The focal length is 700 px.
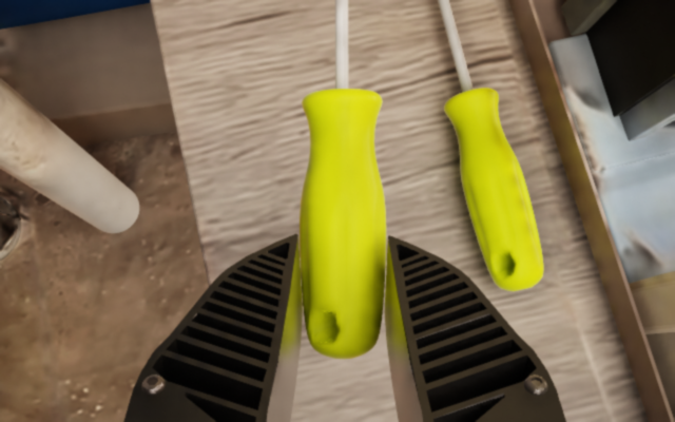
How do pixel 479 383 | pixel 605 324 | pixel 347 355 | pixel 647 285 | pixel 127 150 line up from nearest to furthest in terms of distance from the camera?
pixel 479 383, pixel 347 355, pixel 647 285, pixel 605 324, pixel 127 150

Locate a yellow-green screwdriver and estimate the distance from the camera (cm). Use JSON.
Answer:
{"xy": [355, 309], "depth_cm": 15.2}

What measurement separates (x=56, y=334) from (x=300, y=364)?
775mm

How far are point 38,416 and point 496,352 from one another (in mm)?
963

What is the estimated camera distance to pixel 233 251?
1.020ft

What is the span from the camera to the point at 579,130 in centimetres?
32.0

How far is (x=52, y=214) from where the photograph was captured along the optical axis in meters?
1.012

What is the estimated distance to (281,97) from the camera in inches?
12.83

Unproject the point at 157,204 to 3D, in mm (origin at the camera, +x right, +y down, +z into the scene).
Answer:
(-262, -10, 1026)

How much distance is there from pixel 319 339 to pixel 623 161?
0.216 meters

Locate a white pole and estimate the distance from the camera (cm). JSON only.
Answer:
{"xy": [46, 146], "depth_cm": 73.5}

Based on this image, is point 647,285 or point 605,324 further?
point 605,324

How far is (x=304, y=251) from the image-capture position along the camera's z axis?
0.157 metres

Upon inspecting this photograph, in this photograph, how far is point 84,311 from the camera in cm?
98.5

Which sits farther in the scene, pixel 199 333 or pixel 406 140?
pixel 406 140

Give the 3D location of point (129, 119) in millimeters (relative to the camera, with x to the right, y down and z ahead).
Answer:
(-286, -125, 968)

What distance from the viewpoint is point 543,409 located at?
0.376 ft

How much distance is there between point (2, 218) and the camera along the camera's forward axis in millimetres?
1003

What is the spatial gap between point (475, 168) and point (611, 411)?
123 millimetres
